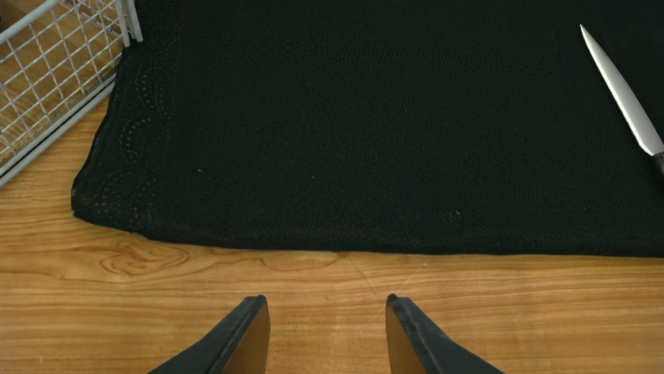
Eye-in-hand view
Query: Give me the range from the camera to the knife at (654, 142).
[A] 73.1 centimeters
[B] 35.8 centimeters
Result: [B] 35.8 centimeters
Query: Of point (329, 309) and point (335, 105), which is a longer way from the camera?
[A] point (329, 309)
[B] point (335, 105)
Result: [B] point (335, 105)
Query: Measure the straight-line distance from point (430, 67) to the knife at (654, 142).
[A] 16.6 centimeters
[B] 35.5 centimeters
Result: [A] 16.6 centimeters
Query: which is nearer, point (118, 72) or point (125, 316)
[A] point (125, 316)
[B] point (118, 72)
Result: [A] point (125, 316)
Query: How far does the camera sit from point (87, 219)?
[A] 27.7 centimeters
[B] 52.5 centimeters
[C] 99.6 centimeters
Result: [A] 27.7 centimeters
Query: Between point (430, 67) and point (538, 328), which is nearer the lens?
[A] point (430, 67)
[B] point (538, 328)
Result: [B] point (538, 328)
